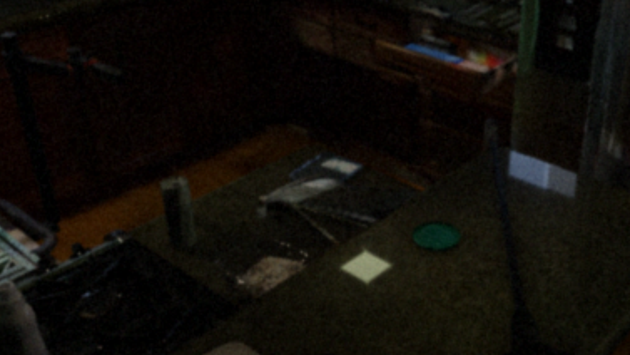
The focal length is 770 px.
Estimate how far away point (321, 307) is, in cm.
119.6
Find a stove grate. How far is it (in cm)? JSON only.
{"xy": [117, 260], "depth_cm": 148.2}
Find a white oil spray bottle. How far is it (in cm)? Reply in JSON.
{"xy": [12, 322], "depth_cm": 113.4}
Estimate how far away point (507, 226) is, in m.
1.375
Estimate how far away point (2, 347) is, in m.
1.345
